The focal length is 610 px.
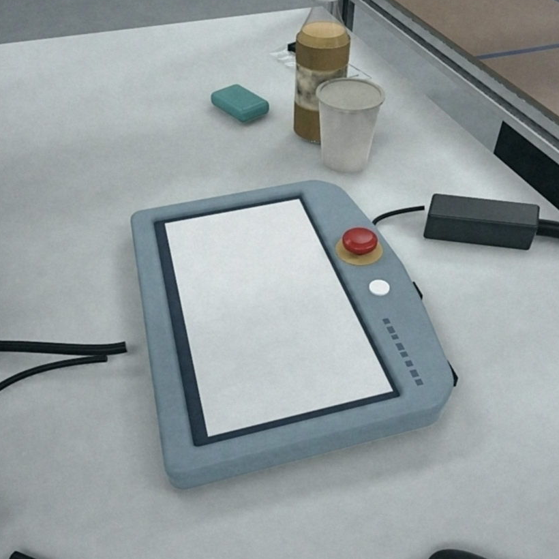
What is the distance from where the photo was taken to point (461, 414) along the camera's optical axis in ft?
1.545

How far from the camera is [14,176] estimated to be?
70.0 cm

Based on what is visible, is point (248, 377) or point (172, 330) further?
point (172, 330)

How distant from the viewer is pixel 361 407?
437 millimetres

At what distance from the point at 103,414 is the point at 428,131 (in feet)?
1.780

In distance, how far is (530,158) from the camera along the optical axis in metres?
1.232

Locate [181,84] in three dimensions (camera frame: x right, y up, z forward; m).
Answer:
(-0.142, 0.283, 0.872)

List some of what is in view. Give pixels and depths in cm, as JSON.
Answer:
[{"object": "drink bottle", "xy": [328, 37], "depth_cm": 66.6}, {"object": "power brick", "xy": [479, 214], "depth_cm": 60.2}, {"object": "teal case", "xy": [237, 95], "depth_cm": 80.7}, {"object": "cup", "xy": [342, 126], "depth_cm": 66.1}]

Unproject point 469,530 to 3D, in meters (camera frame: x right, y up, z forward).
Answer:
(0.126, -0.166, 0.406)

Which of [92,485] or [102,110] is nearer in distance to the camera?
[92,485]

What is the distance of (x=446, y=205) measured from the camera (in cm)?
61.2

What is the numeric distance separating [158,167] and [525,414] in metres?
0.477

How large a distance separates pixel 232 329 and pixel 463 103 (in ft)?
7.292

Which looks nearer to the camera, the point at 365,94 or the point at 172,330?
the point at 172,330

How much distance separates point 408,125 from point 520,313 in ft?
1.117

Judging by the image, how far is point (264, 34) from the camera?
1011 mm

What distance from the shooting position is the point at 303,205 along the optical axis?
0.618 meters

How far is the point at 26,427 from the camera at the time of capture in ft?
1.508
